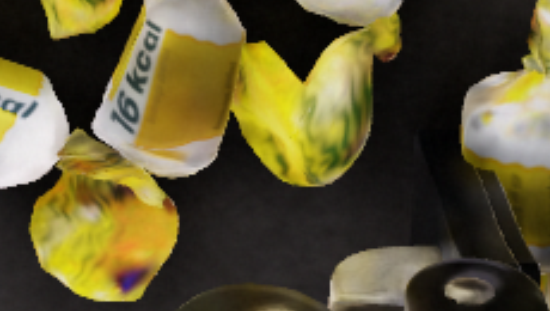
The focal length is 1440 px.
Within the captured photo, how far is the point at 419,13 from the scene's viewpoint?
174mm

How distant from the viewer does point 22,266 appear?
187 mm

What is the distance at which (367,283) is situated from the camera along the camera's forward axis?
139 millimetres

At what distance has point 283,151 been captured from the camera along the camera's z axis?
6.39 inches

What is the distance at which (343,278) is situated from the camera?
0.140m

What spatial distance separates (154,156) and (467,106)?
0.120 ft

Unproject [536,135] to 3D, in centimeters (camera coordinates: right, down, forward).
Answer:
(2.8, -0.2, 15.4)

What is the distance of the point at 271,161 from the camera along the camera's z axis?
16.5 cm

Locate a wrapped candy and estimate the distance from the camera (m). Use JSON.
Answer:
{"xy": [163, 68], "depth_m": 0.161}

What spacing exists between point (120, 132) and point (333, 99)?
0.088ft

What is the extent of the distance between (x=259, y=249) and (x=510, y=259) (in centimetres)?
5.5

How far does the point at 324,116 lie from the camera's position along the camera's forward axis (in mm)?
152

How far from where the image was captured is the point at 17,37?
17.5cm

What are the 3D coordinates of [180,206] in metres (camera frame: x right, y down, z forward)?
(-0.012, 0.007, 0.184)
